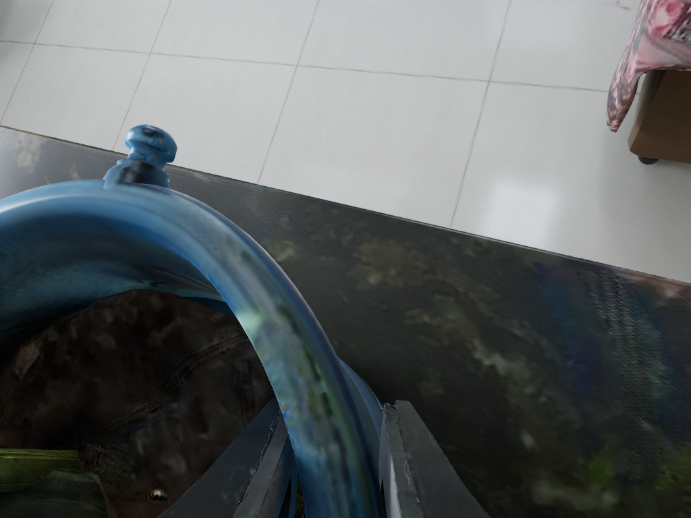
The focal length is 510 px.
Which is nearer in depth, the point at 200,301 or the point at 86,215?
The point at 86,215, it seems.

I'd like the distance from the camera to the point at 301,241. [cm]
I'd say 22.4 cm.

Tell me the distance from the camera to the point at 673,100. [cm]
85.6 cm.

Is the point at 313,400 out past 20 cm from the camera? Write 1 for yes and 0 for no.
0

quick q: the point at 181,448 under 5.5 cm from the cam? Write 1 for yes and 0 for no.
0

